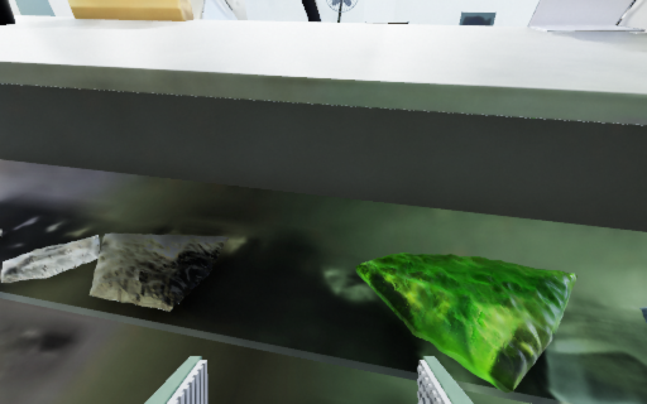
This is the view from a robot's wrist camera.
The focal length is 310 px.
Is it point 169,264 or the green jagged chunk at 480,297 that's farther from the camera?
Point 169,264

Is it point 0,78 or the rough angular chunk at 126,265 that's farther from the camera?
The rough angular chunk at 126,265

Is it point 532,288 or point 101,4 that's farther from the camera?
Point 101,4

